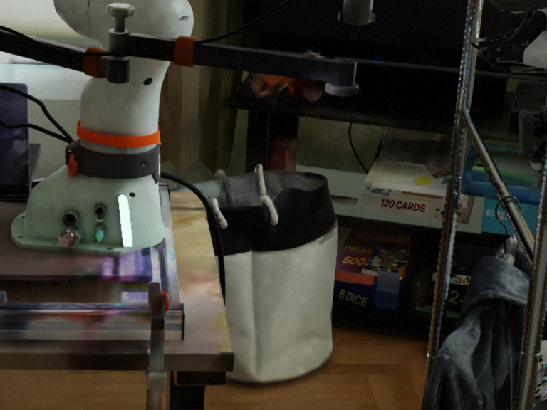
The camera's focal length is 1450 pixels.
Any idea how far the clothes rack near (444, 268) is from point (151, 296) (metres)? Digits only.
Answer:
0.85
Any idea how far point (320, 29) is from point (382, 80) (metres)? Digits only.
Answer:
0.21
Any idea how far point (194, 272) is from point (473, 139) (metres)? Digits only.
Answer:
0.53
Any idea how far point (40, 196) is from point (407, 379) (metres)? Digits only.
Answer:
1.60
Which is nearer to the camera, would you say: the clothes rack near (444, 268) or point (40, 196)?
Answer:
point (40, 196)
